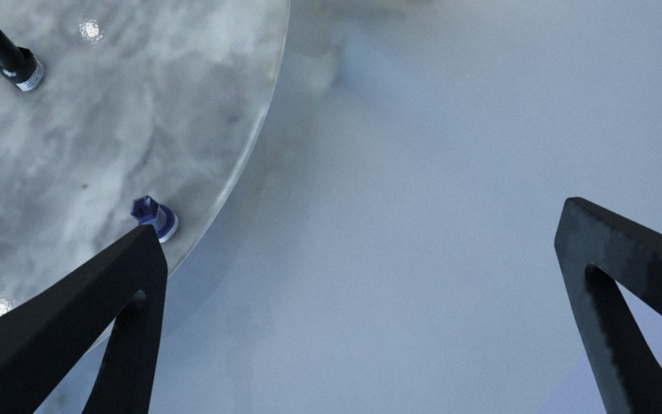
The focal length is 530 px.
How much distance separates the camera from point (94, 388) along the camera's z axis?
10.2cm

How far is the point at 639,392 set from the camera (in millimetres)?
97

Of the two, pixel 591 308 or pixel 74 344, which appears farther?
pixel 591 308

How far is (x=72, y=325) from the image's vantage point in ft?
0.268

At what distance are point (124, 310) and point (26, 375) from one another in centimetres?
3.9

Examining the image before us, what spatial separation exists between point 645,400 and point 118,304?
0.319ft

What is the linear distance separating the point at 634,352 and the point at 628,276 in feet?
0.061

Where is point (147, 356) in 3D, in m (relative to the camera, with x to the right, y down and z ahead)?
(-0.038, 0.030, 0.109)

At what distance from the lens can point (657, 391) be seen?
0.097m

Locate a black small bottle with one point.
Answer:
(34, 75)

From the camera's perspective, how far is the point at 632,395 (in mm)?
97

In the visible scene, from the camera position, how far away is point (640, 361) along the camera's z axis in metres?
0.100

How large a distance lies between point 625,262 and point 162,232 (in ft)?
1.390

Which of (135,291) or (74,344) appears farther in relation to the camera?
(135,291)

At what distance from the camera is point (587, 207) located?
10.6 centimetres

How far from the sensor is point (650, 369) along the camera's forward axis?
9.9 centimetres

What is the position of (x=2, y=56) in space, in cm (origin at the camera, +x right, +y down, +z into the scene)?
(-27.6, -12.6, 44.7)
